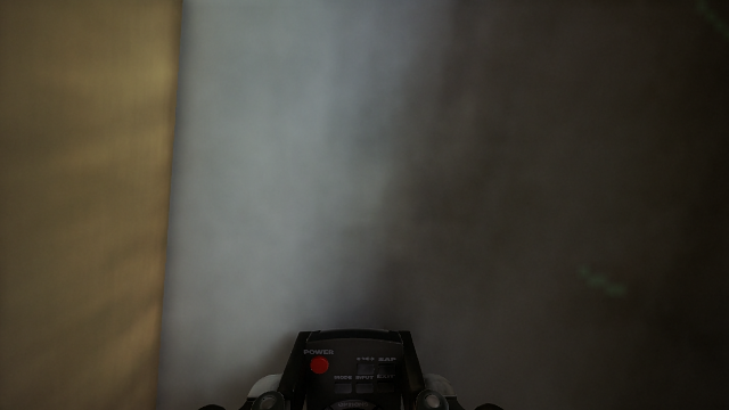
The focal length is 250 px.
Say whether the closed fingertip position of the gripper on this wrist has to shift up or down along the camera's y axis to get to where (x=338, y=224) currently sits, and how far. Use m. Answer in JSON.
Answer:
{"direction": "up", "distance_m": 0.067}

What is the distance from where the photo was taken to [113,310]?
122 mm

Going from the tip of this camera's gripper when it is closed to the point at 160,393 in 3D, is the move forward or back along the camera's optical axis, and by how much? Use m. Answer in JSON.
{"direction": "forward", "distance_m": 0.025}

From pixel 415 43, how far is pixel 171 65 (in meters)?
0.127

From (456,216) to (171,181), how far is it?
16.5cm

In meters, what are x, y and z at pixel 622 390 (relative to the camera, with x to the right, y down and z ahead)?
(0.165, 0.118, 0.159)

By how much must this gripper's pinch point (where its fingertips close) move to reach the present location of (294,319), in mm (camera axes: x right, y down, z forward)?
(-38, -7, 15)

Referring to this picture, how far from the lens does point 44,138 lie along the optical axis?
0.279ft

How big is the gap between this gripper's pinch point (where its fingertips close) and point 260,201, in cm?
9.8

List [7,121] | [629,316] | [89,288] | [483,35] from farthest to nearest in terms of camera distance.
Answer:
[629,316], [483,35], [89,288], [7,121]

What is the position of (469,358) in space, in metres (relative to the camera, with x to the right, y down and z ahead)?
(0.067, 0.097, 0.157)

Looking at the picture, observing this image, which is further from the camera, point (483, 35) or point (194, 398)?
point (194, 398)

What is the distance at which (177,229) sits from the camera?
5.82 inches

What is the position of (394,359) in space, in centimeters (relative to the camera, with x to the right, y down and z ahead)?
(1.4, 7.3, 11.8)

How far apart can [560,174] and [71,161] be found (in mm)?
225

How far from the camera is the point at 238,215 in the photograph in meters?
0.146

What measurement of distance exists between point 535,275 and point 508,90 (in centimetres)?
10.7

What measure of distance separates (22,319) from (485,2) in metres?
0.235

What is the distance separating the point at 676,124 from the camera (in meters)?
0.134

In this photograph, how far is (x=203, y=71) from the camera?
134 mm

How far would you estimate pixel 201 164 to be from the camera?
14.2 centimetres

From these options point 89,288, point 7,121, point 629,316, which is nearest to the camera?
point 7,121

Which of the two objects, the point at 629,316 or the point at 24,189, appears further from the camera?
the point at 629,316

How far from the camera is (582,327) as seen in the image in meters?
0.153

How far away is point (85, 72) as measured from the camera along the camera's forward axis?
0.093 meters

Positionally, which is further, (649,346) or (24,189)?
(649,346)

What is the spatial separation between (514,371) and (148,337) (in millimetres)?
226
